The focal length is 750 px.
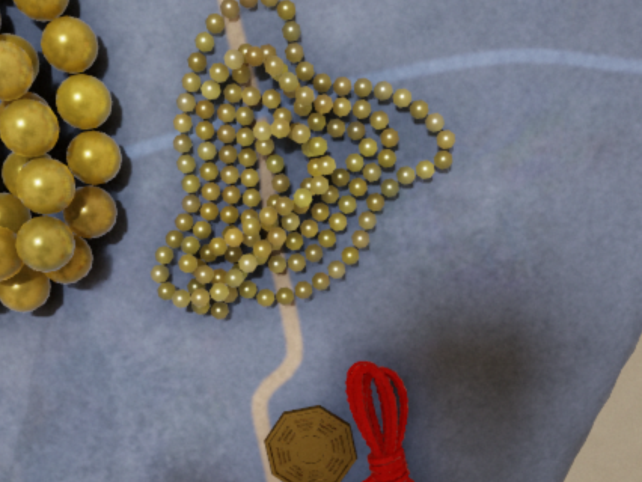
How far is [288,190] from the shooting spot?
0.545 ft

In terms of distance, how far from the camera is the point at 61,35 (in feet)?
0.49

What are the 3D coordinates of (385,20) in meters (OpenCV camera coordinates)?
(0.014, -0.046, 0.161)

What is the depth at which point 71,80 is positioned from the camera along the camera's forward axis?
15.3 centimetres

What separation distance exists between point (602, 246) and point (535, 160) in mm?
25

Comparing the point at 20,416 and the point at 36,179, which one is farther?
the point at 20,416

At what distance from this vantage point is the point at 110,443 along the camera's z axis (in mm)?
174

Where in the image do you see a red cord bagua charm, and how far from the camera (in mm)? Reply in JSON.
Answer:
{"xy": [360, 375], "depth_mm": 164}

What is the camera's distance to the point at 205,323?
0.17 metres

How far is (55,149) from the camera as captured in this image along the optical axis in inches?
6.47

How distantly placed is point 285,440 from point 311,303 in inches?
1.29

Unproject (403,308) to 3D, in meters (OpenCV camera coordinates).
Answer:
(0.019, 0.015, 0.171)

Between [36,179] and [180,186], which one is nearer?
[36,179]

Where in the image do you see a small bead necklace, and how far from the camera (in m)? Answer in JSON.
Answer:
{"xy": [275, 202], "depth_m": 0.162}

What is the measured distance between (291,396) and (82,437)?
5.1 cm

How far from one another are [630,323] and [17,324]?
14.1 centimetres

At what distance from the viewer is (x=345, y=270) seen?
0.555ft

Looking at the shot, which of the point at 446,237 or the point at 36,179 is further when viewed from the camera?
the point at 446,237

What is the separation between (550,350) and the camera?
6.78 inches
